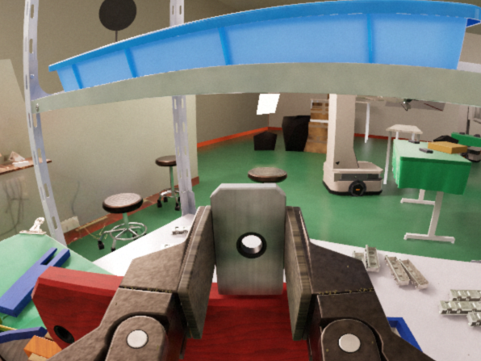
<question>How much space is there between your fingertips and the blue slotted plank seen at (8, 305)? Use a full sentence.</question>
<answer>The distance from the fingertips to the blue slotted plank seen at (8, 305) is 16.1 inches.</answer>
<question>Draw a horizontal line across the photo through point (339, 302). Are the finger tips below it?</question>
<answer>No.</answer>
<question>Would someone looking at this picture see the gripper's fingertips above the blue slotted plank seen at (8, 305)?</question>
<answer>Yes.</answer>
